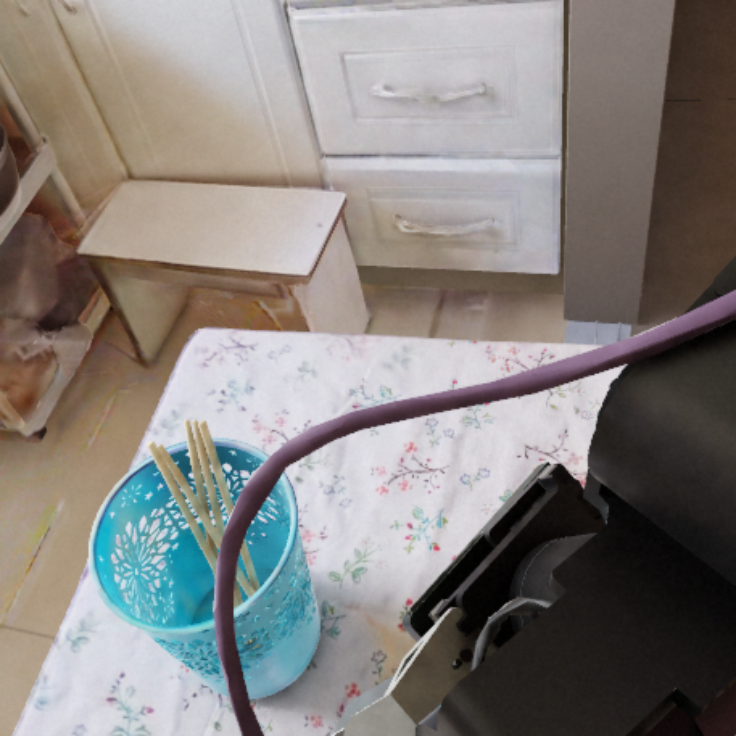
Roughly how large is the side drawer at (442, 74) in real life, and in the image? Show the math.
True span ≈ 31.1 cm
Opposite edges: (305, 74), (562, 74)
Span in the image = 562 - 305 = 257 px
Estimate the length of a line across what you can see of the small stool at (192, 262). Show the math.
True span ≈ 38.1 cm
Opposite edges: (96, 277), (350, 240)
Span in the image = √((350 - 96)² + (277 - 240)²) = 257 px
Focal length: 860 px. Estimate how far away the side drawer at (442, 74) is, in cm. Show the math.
Distance from the camera = focal length · true span / span in the image = 860 · 31.1 / 257 = 104.1 cm
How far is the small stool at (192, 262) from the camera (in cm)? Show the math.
Distance from the camera = focal length · true span / span in the image = 860 · 38.1 / 257 = 127.5 cm
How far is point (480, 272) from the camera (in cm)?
134.2
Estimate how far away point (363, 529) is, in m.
0.666
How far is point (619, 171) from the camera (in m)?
1.066
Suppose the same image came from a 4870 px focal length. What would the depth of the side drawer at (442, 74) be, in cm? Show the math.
Distance from the camera = focal length · true span / span in the image = 4870 · 31.1 / 257 = 589.3 cm
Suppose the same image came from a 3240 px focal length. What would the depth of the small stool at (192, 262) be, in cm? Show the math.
Distance from the camera = focal length · true span / span in the image = 3240 · 38.1 / 257 = 480.3 cm
